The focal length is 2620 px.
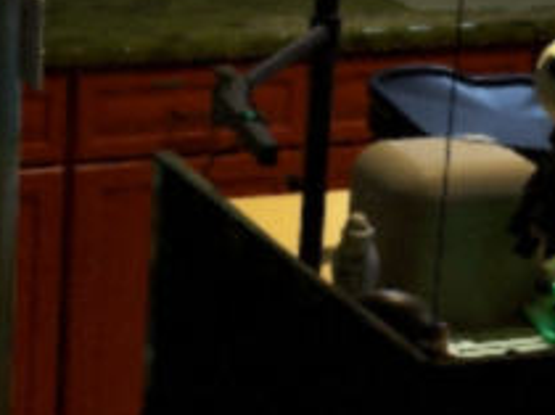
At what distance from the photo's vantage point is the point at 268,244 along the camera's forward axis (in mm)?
2583

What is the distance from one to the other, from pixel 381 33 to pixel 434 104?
99.4cm

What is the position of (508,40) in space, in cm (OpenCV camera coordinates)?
(41.8, -30.1, 475.5)

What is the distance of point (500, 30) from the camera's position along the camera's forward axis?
4.732m

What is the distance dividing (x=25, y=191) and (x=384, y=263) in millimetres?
1226

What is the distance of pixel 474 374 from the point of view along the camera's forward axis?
7.538 feet

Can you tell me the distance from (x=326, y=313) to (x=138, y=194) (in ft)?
6.969

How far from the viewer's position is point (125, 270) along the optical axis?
459.8 cm

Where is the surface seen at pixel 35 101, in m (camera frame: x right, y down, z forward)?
(-0.409, -0.179, 4.437)

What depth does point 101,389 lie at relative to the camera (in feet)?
15.271

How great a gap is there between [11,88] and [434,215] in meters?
0.560

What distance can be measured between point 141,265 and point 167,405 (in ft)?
5.729

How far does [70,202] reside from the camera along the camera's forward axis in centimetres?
453.4

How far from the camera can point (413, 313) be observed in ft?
7.953

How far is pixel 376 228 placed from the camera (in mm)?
3403

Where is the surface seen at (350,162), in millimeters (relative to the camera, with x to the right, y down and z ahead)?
(130, -81, 4713)

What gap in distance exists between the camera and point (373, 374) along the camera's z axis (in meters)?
2.382
